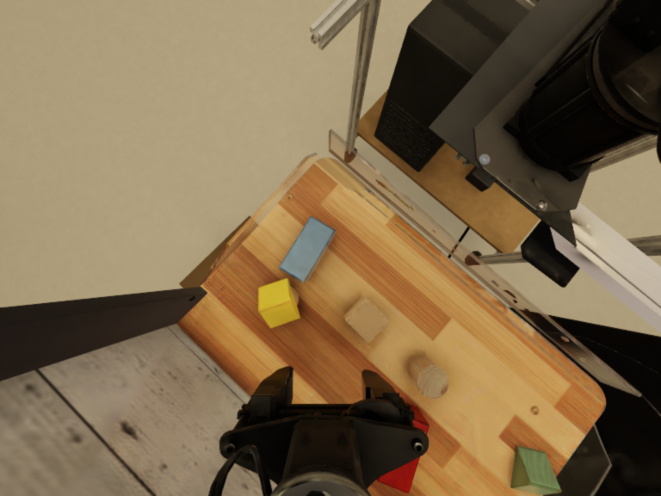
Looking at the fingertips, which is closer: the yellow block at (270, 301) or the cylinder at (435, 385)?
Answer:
yellow block
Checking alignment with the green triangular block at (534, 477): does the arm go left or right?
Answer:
right
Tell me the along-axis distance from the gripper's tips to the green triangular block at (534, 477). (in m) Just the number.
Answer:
0.051
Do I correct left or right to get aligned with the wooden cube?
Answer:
right
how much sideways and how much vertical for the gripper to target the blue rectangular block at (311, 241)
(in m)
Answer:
0.016 left, 0.112 up
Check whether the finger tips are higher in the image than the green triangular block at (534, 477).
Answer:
yes
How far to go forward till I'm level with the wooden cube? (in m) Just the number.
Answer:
0.039
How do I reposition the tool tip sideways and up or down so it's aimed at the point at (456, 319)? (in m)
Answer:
0.135 right, 0.034 up
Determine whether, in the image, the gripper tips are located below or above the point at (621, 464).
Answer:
above
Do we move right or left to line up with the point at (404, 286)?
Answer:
right
